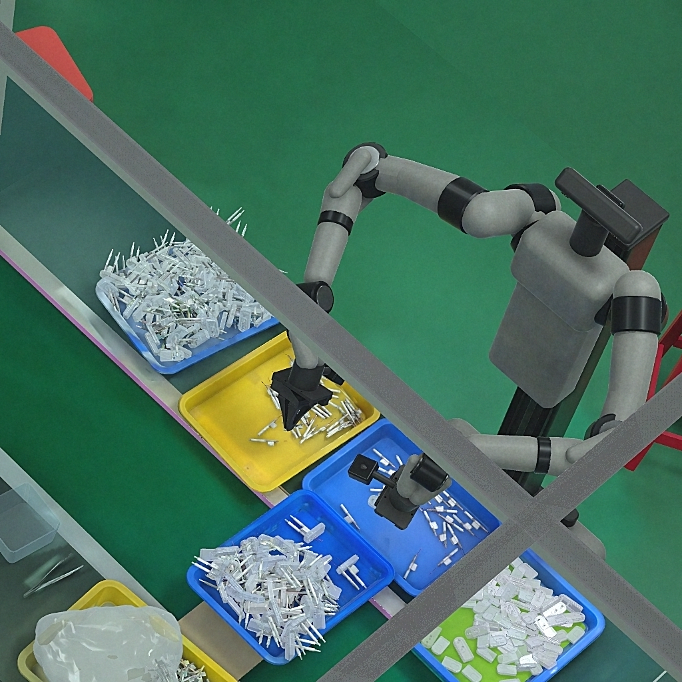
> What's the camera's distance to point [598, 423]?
4.11 m.
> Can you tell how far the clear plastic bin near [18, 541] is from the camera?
4.30 m.
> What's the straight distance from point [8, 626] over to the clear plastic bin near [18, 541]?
0.17 m.
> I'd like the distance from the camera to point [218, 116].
5.97 m.
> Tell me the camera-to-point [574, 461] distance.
4.08 m.
